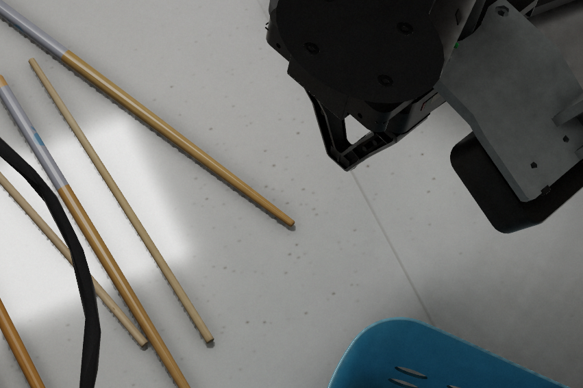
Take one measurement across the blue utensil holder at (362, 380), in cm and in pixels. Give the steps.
True size ≈ 10.1 cm
Edge pixels: (328, 384), (563, 384)
Size in pixels = 563 - 328 = 235 px
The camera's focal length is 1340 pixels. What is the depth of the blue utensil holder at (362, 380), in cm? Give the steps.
Distance = focal length × true size / size in pixels = 1340 × 10.1 / 235 = 57.6 cm
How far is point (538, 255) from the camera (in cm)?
74.2
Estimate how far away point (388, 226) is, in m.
0.743
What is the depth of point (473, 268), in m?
0.736
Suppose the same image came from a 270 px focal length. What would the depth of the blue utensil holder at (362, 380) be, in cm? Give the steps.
Distance = focal length × true size / size in pixels = 270 × 10.1 / 235 = 11.6 cm
